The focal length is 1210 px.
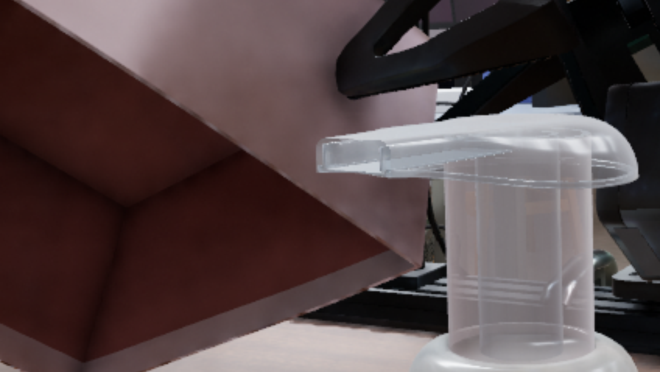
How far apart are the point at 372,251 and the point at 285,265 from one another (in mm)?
46

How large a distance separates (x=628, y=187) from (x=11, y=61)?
26.4 cm

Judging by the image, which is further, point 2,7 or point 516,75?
point 2,7

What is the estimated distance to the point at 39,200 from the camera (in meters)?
0.515

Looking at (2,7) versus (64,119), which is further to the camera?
(64,119)

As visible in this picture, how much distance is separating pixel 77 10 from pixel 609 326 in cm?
42.4

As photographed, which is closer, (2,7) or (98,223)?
(2,7)

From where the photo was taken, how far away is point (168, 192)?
0.526m

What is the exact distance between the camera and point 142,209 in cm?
53.6

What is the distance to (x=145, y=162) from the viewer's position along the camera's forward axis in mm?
515

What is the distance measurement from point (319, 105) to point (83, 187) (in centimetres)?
19.7

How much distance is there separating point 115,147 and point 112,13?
195 mm

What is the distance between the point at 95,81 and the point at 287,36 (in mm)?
130

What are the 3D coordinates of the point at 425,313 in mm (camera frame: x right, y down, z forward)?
(57, 76, 720)

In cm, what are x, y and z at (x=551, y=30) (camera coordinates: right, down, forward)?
(6.1, -4.3, 32.7)

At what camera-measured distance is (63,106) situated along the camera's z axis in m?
0.489

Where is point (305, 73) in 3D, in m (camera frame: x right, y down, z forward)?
(-0.007, -0.034, 0.369)

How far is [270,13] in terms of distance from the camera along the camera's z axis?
0.366 m

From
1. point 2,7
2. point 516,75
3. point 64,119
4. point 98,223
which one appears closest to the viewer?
point 516,75

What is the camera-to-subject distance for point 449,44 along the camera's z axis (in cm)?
34.7

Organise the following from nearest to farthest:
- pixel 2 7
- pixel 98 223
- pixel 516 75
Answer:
1. pixel 516 75
2. pixel 2 7
3. pixel 98 223

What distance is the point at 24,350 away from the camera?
1.600ft

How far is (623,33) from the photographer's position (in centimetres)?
33.5
